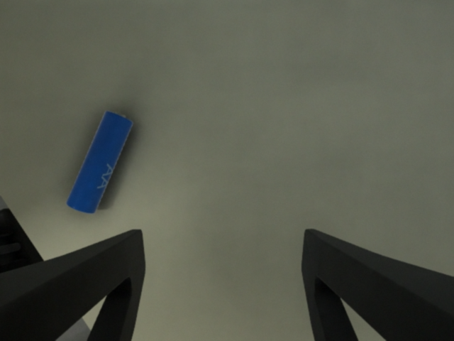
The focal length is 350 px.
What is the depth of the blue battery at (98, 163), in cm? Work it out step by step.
Actual size ~ 4.9 cm
Edges: (79, 210), (120, 113)
Size in the image = sqrt((120 - 79)**2 + (210 - 113)**2) = 105 px
Distance from the camera = focal length * actual size / size in the image = 350 * 4.9 / 105 = 16.3 cm
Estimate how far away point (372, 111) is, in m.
0.172
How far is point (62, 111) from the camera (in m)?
0.182
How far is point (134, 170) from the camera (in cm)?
17.7
